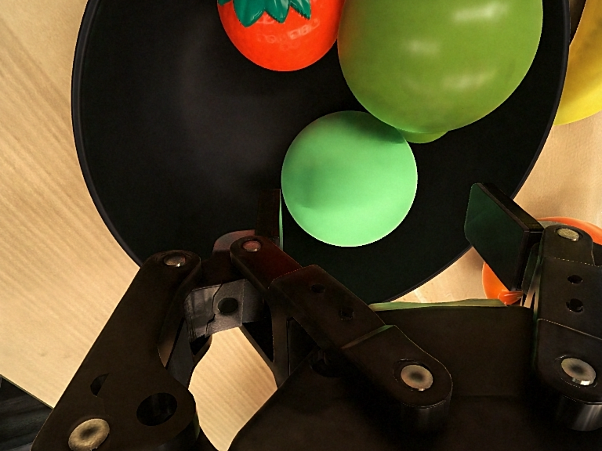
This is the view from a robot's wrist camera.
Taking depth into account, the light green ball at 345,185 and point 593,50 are 15.0 centimeters apart.
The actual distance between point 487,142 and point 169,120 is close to 14.0 centimeters.
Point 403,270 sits 20.3 centimeters from the camera.
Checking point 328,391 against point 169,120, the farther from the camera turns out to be point 169,120.
